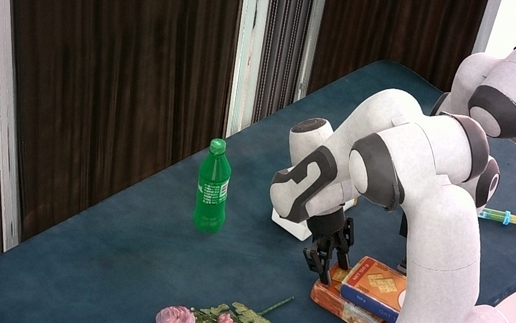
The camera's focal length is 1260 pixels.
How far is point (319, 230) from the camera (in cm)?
241.8
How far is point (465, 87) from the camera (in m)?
2.277
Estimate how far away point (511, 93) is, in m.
2.158
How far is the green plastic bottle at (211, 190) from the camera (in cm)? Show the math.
Physical size ~ 6.0 cm
Opposite edges: (197, 189), (226, 193)
Apparent size = sqrt((226 - 197)**2 + (193 - 189)**2) = 29 px
Distance from the camera = focal length * physical size / apparent size = 1260 * 6.0 / 29 = 260.7 cm
